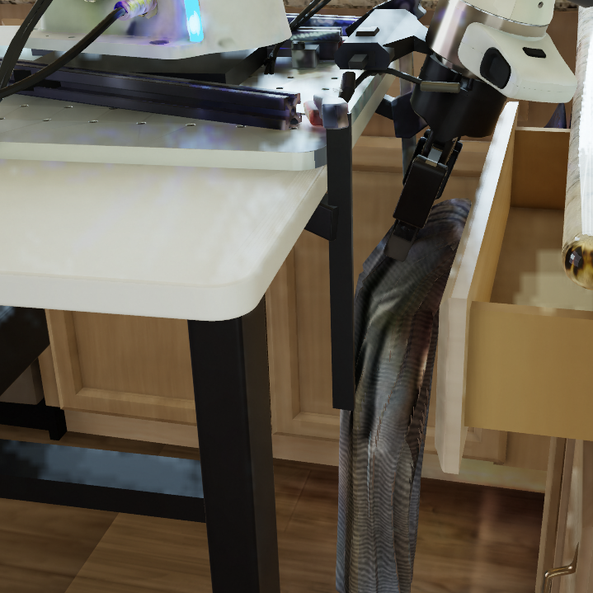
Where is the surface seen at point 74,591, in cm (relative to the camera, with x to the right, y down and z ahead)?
(-36.4, 48.4, 162.4)

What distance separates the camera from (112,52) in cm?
74.9

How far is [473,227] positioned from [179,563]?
1117 mm

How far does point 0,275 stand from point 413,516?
60.6cm

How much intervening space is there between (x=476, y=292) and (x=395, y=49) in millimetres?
205

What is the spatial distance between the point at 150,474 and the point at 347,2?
2.540 ft

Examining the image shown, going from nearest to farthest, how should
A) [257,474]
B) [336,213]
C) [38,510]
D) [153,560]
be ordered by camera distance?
1. [336,213]
2. [257,474]
3. [153,560]
4. [38,510]

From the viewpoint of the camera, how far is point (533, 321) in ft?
2.13

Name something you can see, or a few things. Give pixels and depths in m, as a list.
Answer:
- wooden cabinet door (576, 520): 0.971 m

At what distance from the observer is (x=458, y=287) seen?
0.64m

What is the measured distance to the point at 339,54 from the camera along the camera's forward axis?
754 millimetres

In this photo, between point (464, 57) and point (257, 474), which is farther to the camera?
point (257, 474)

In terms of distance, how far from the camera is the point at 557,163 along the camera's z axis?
1.04 m

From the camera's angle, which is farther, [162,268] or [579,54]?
[579,54]

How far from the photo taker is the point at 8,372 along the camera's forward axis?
3.808ft

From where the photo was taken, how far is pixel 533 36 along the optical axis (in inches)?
29.76

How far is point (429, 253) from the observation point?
2.738 ft

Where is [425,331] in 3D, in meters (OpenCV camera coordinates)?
(0.115, 0.031, 0.881)
